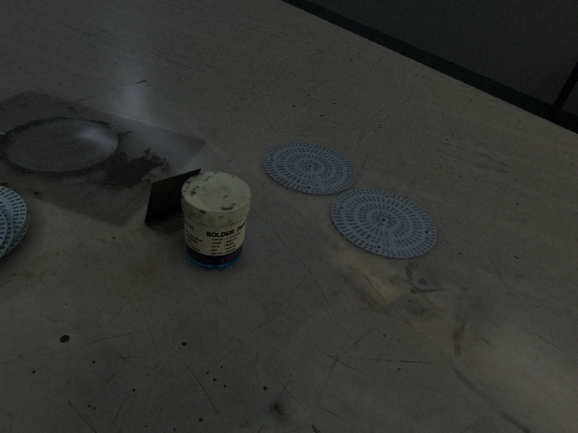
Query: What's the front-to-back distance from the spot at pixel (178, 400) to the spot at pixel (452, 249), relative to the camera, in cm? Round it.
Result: about 18 centimeters
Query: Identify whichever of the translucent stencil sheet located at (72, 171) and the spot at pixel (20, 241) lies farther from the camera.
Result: the translucent stencil sheet located at (72, 171)
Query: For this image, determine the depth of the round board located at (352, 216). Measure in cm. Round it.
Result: about 50 centimeters
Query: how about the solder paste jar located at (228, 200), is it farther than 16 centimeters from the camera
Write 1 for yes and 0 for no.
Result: 1
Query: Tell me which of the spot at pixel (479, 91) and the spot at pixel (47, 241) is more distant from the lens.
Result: the spot at pixel (479, 91)
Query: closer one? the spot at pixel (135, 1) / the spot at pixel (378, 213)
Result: the spot at pixel (378, 213)
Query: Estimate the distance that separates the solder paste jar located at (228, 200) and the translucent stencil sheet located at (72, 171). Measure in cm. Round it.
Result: about 23 centimeters
